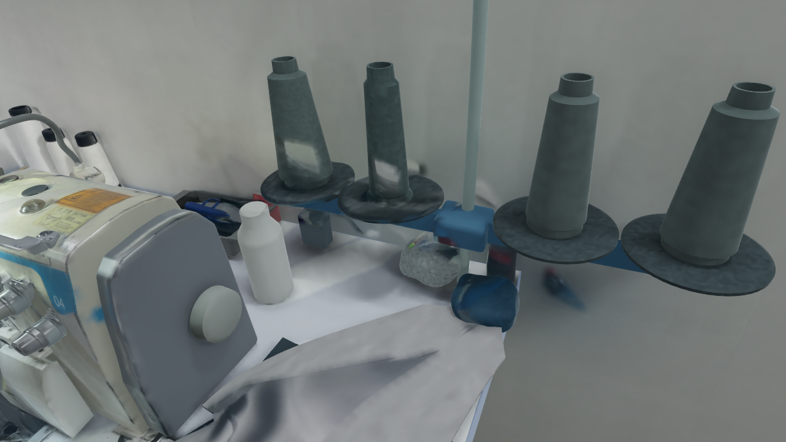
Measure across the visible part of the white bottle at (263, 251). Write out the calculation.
Actual size ≈ 5.7 cm
Edge pixels: (243, 257), (285, 246)
Size in the image = √((285 − 243)² + (257 − 246)²) = 43 px
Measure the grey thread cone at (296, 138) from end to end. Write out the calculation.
Actual size ≈ 17.8 cm
Edge pixels: (274, 58), (310, 189)
Size in the image = √((310 − 274)² + (189 − 58)²) = 136 px
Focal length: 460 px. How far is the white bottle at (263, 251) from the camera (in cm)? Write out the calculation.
Distance = focal length × actual size ÷ size in the image = 460 × 5.7 ÷ 43 = 61.0 cm
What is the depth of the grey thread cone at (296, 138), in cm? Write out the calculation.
Distance = focal length × actual size ÷ size in the image = 460 × 17.8 ÷ 136 = 60.2 cm
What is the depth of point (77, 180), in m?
0.503
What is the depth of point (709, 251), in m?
0.451
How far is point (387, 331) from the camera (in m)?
0.560
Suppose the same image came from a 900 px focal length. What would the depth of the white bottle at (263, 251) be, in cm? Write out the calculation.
Distance = focal length × actual size ÷ size in the image = 900 × 5.7 ÷ 43 = 119.3 cm
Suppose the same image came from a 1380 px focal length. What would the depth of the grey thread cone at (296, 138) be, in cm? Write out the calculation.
Distance = focal length × actual size ÷ size in the image = 1380 × 17.8 ÷ 136 = 180.6 cm
